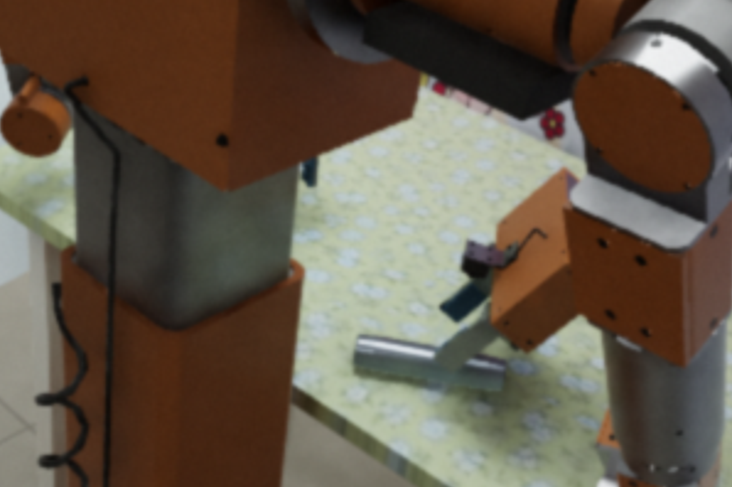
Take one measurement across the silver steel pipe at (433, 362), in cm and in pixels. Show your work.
Real span: about 14.0 cm
Edge pixels: (354, 349), (505, 375)
Span in the image = sqrt((505 - 354)^2 + (375 - 349)^2) = 153 px
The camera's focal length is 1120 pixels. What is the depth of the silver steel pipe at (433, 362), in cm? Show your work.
Distance = focal length * real span / span in the image = 1120 * 14.0 / 153 = 102.5 cm
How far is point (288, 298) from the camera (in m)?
0.86
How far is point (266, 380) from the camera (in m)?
0.89
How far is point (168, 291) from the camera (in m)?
0.78
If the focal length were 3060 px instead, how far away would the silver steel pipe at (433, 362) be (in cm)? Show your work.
Distance = focal length * real span / span in the image = 3060 * 14.0 / 153 = 280.0 cm
